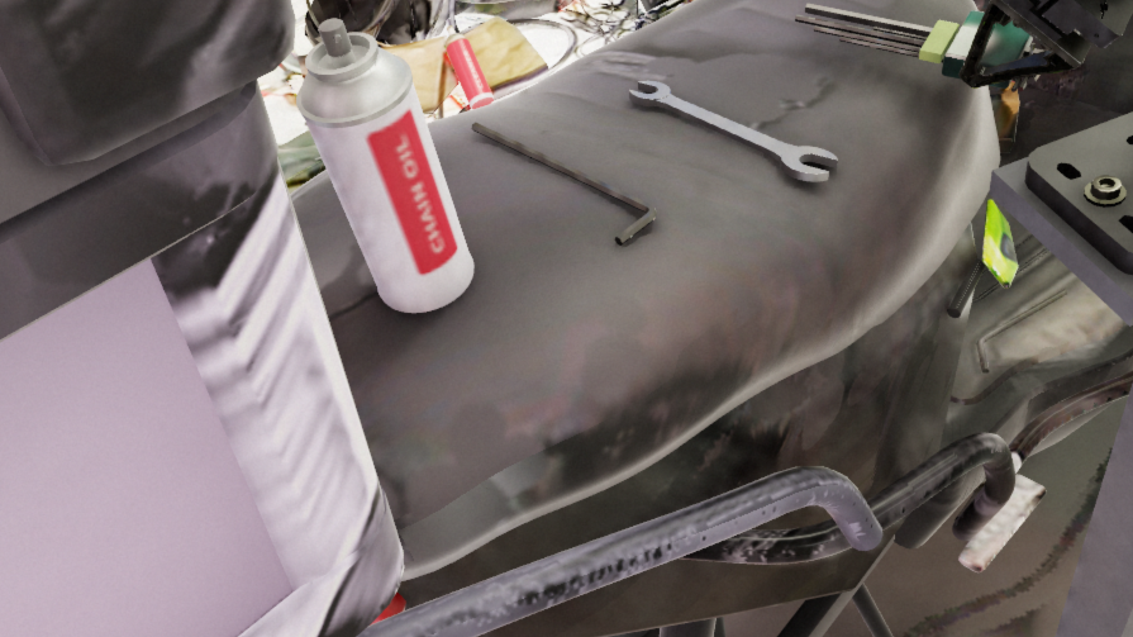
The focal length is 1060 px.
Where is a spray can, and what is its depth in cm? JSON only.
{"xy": [343, 82], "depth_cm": 45.0}
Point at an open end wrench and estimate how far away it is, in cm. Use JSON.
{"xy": [685, 109], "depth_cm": 68.8}
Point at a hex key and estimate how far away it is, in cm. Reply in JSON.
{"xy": [558, 165], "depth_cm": 61.2}
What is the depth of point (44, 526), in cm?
26.7
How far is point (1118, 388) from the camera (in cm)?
101.5
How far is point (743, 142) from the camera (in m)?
0.660
